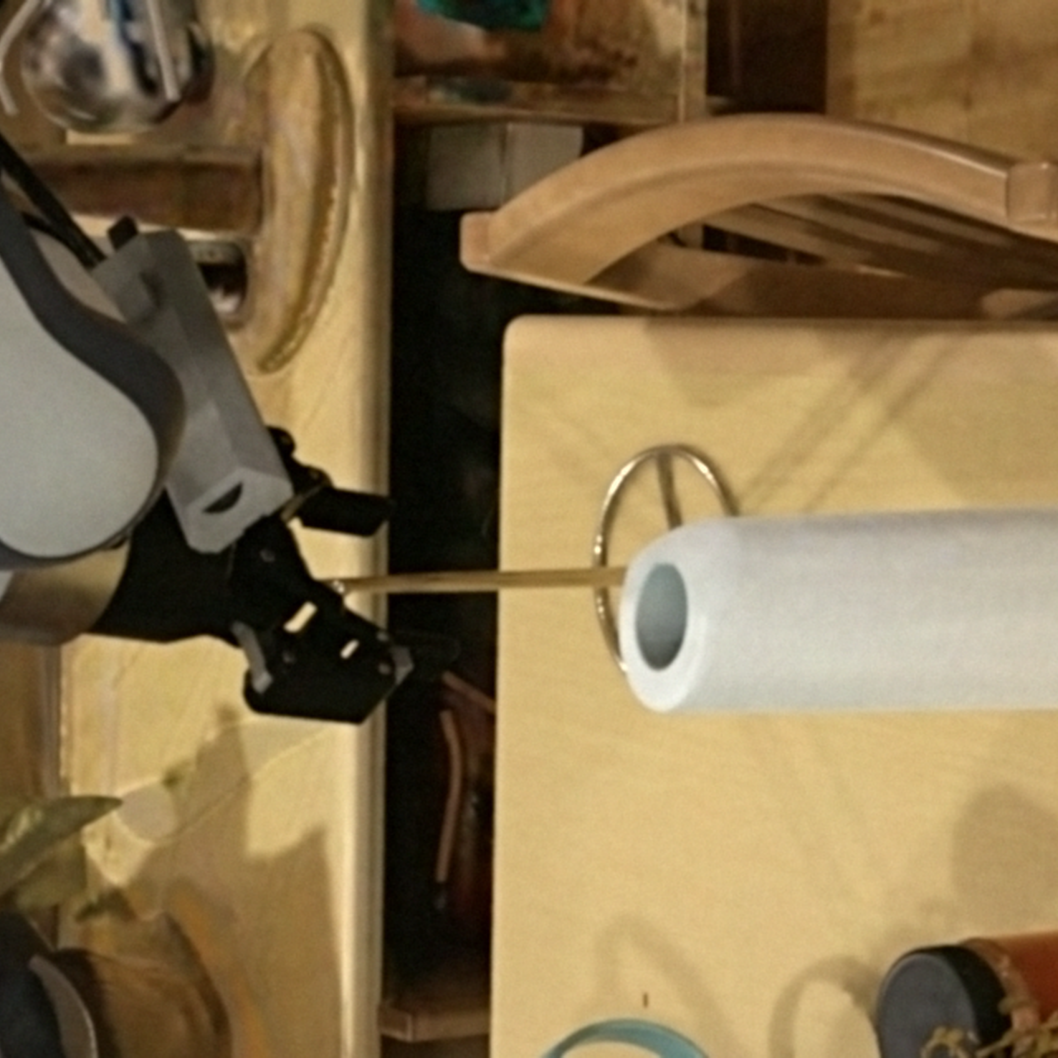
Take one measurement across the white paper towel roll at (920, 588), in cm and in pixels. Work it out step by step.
True size ~ 8.4 cm
Edge pixels: (917, 510), (925, 709)
Size in the image = sqrt((925 - 917)**2 + (709 - 510)**2) = 199 px
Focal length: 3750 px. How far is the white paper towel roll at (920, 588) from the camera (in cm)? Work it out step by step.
Distance from the camera = focal length * true size / size in the image = 3750 * 8.4 / 199 = 158.3 cm
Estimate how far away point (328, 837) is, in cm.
291.9
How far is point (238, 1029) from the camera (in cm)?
303.5
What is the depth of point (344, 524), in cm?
158.2
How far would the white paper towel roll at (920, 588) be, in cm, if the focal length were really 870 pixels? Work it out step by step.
Distance from the camera = focal length * true size / size in the image = 870 * 8.4 / 199 = 36.7 cm
